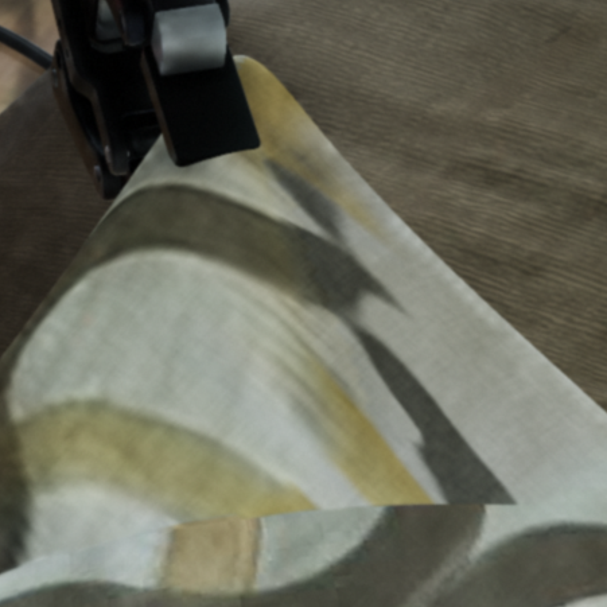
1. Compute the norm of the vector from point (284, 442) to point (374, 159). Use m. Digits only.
0.58
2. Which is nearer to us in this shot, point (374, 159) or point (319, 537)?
point (319, 537)
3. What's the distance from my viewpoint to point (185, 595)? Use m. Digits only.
0.70
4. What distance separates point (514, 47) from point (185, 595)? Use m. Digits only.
0.70
